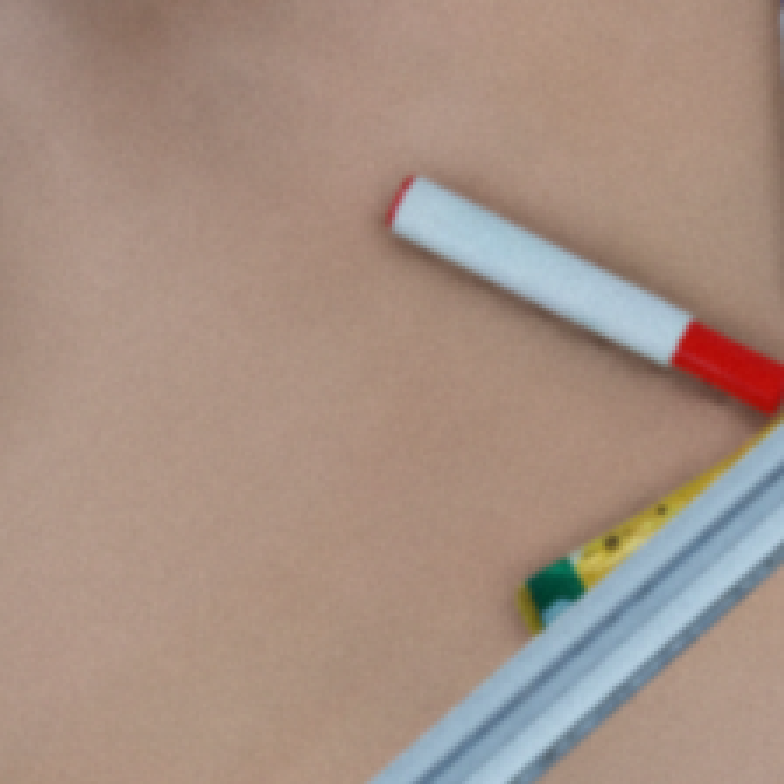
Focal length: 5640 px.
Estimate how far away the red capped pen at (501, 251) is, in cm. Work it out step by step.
Physical size ≈ 9.4 cm
Endpoints: (395, 198), (678, 340)
Size in pixels = √((678 - 395)² + (340 - 198)²) = 317 px
Distance = focal length · physical size / size in pixels = 5640 · 9.4 / 317 = 167.2 cm
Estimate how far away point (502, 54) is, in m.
1.72
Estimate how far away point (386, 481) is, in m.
1.67
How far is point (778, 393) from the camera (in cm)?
166.9
